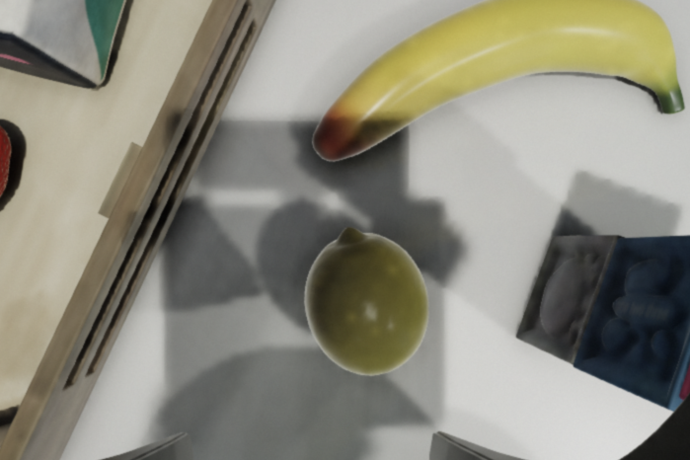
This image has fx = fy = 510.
The camera sees the dark blue block located at [646, 304] at a depth of 17.0cm.
Relative to my fingers, the toy banana located at [499, 40] is on my right.
From the fingertips, the distance to the gray block located at [557, 280] comes to 13.9cm.
The lateral correction needed for the lemon is to the right.
